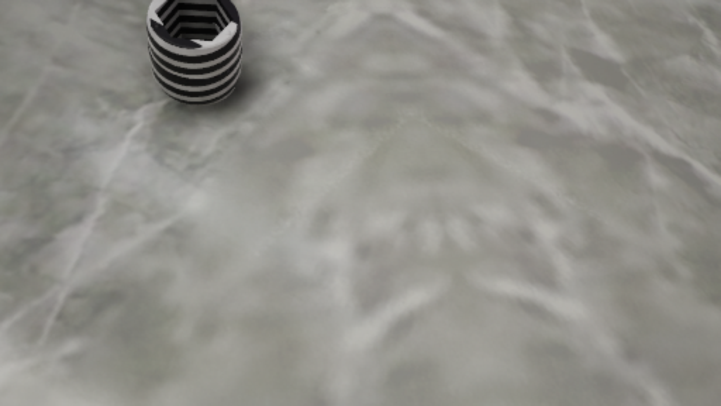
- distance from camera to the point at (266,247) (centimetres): 13.8
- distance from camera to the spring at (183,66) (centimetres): 14.0
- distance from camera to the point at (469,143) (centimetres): 16.7
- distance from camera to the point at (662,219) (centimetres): 16.8
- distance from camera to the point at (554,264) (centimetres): 15.2
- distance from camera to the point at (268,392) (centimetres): 12.2
